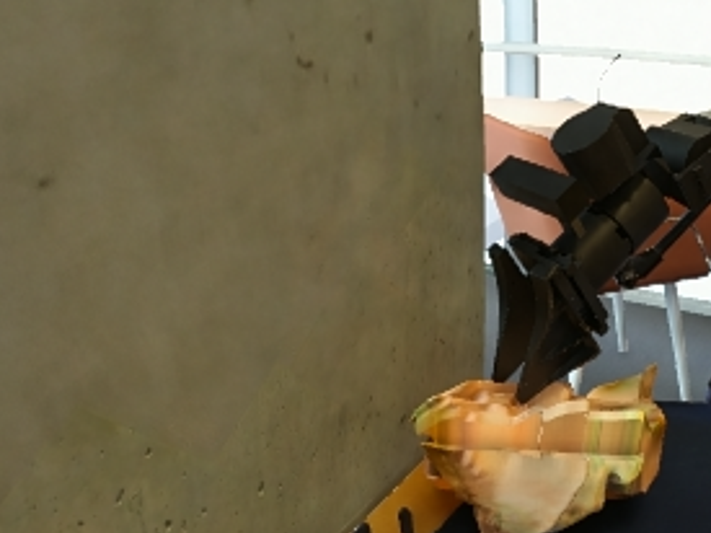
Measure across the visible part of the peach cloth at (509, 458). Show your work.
Physical span ≈ 19.9 cm
Edge pixels: (424, 467), (661, 444)
Span in pixels = √((661 - 424)² + (467 - 444)²) = 238 px
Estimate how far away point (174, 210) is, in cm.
47.8
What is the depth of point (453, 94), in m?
0.750
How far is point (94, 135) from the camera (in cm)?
41.8
